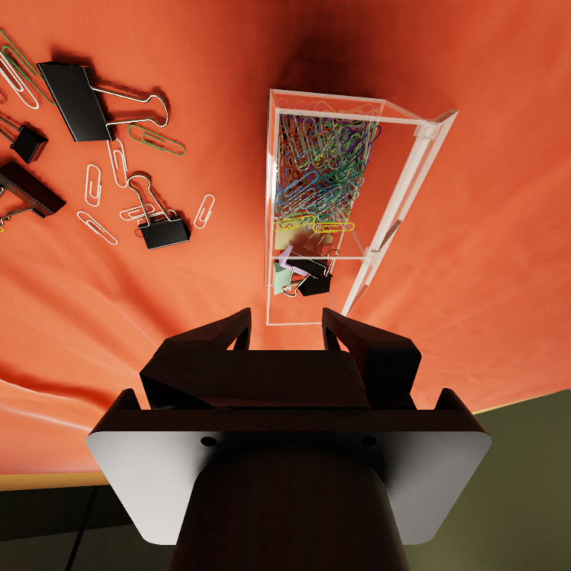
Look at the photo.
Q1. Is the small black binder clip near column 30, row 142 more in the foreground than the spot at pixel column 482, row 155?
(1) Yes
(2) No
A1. (1) Yes

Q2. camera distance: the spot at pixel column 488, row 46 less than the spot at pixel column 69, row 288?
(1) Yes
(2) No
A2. (1) Yes

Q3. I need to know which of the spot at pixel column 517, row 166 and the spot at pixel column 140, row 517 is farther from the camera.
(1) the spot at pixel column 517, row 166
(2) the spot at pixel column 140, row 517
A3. (1) the spot at pixel column 517, row 166

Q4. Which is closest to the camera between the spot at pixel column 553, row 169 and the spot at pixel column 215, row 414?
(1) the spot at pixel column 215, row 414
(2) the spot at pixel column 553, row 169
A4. (1) the spot at pixel column 215, row 414

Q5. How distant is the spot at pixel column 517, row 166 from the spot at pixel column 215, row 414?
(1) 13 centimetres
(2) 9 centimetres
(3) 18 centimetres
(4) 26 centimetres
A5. (4) 26 centimetres

